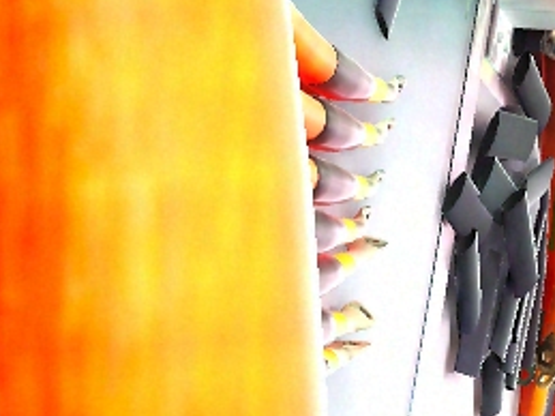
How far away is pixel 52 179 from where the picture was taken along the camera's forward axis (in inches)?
3.11

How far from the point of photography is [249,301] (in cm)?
8.0

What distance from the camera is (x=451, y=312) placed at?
932 mm

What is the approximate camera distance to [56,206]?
0.079 meters

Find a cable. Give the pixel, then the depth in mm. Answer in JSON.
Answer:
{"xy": [333, 189], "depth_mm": 653}

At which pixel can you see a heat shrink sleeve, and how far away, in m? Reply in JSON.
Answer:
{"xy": [528, 279], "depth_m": 0.961}

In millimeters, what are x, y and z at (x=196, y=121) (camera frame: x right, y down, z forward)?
(-4, -4, 79)

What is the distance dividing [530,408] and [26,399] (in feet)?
3.475

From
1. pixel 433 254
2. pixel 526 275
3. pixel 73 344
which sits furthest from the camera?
pixel 526 275

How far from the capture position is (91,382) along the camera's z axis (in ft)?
0.256

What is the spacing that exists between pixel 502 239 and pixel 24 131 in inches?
35.32

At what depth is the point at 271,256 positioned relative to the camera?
0.265ft

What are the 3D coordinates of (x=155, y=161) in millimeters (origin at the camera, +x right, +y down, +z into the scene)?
(-6, -2, 78)

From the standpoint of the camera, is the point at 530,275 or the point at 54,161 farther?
the point at 530,275

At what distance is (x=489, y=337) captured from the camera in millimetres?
981

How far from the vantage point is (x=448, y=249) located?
0.901 meters

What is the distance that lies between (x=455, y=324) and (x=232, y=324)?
0.875 m
